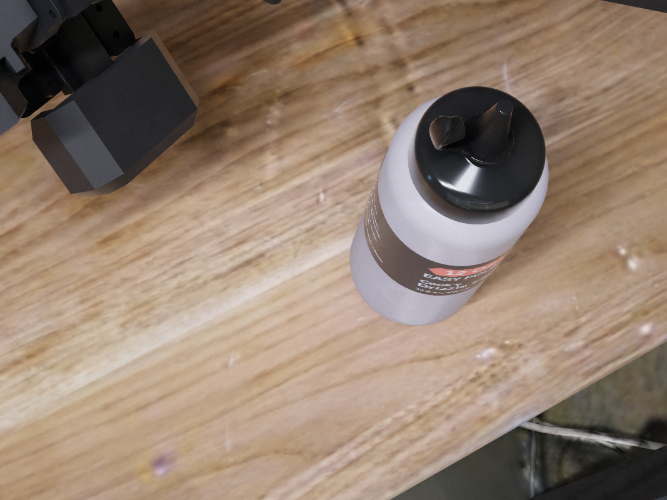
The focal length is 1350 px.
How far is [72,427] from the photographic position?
0.596 m

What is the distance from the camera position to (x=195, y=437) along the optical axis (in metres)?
0.600

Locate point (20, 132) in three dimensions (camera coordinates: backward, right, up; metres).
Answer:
(-0.631, -0.146, 0.055)

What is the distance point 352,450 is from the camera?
1.985ft

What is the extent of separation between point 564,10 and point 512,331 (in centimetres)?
16.8

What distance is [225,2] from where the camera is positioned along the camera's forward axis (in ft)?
2.161

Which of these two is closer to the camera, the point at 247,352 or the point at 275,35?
the point at 247,352

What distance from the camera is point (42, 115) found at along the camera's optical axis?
50.1 cm

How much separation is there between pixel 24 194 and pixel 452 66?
0.214 metres

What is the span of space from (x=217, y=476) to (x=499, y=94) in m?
0.223

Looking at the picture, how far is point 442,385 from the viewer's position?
0.617 meters

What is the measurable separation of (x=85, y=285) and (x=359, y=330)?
0.415 ft

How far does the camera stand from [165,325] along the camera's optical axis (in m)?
0.613

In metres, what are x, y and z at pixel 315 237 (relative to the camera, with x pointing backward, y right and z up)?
(-0.631, -0.008, 0.006)

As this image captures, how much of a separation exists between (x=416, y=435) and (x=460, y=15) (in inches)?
8.29

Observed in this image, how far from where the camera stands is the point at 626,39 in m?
0.674

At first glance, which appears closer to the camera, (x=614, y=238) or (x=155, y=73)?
(x=155, y=73)

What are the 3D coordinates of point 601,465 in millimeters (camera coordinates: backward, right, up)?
(-1501, 300, -241)

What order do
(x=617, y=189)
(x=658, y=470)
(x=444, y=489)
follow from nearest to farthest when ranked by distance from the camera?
1. (x=617, y=189)
2. (x=658, y=470)
3. (x=444, y=489)

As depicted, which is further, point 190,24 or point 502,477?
point 502,477

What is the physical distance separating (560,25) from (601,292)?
0.138 meters

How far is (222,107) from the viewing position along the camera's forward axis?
2.112 ft

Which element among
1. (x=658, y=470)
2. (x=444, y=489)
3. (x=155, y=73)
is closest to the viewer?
(x=155, y=73)
